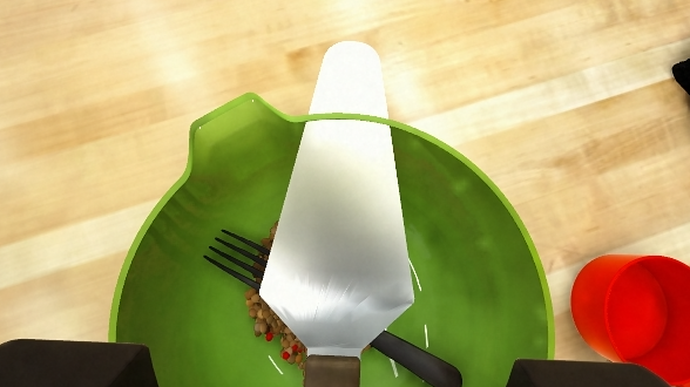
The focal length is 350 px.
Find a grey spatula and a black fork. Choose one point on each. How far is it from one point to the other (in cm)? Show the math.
Grey spatula: at (345, 284), depth ≈ 13.9 cm
Black fork: at (392, 347), depth ≈ 19.4 cm
Difference across the image ≈ 5.9 cm
Depth difference = 19.4 − 13.9 = 5.5 cm
Straight-line distance = √(difference across the image² + depth difference²) = √(5.9² + 5.5²) = 8.1 cm
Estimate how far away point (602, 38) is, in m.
0.277
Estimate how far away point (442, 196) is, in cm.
20.4
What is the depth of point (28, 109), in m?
0.245
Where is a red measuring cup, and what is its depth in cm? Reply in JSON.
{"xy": [660, 314], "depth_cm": 24.2}
